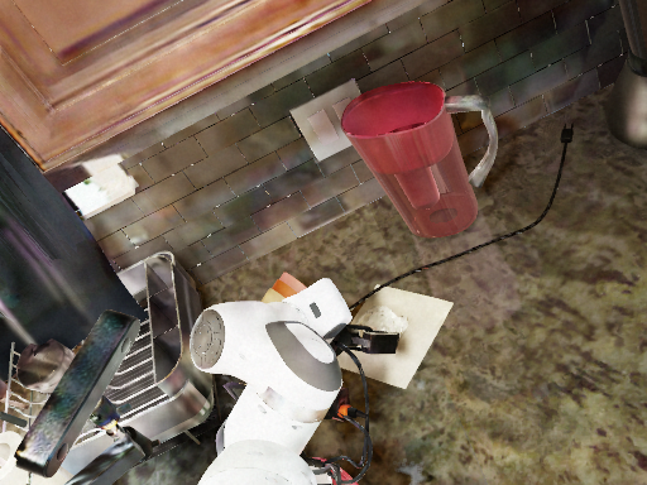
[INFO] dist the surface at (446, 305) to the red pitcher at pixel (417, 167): 21.3 centimetres
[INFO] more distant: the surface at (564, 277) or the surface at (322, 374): the surface at (564, 277)
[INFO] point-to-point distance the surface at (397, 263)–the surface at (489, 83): 33.7 centimetres
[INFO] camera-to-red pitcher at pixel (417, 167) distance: 113.5 centimetres
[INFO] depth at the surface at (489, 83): 128.1 centimetres
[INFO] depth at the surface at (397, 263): 126.4 centimetres
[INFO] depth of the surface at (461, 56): 123.7 centimetres
